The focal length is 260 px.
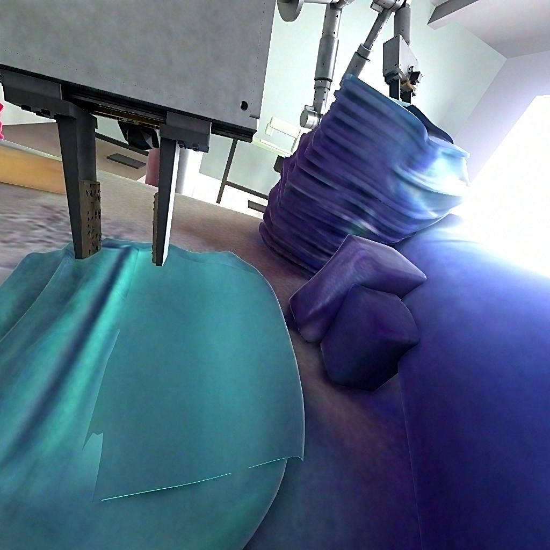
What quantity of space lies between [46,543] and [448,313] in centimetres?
30.0

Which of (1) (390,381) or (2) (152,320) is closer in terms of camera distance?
(2) (152,320)

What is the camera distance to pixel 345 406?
27.7 cm

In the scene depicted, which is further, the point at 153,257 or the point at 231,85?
the point at 153,257

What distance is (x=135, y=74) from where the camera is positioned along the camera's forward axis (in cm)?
12.7

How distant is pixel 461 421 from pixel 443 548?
0.063 metres

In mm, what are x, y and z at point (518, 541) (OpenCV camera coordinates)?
(101, 111, 106)

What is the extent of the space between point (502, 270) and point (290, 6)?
3.035 ft

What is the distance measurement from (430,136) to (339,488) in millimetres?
463

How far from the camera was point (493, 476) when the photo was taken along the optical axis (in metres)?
0.126

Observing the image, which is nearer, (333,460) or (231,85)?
(231,85)

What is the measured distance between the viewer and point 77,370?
0.153 m

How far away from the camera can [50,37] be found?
115mm

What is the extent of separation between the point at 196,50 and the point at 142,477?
20.9 centimetres

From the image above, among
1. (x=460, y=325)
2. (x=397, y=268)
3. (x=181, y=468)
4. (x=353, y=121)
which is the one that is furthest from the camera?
(x=353, y=121)

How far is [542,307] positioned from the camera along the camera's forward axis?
20.2 cm

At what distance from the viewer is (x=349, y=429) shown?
25.6cm

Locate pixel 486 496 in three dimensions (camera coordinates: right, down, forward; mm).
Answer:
(102, 107, 123)

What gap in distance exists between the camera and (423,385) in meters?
0.201

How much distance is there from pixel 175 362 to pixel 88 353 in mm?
53

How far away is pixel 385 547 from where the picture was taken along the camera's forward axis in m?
0.186

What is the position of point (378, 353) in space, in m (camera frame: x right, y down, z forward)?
(0.102, 0.077, 0.251)

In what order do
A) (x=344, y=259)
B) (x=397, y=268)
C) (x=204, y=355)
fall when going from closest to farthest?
(x=204, y=355), (x=397, y=268), (x=344, y=259)
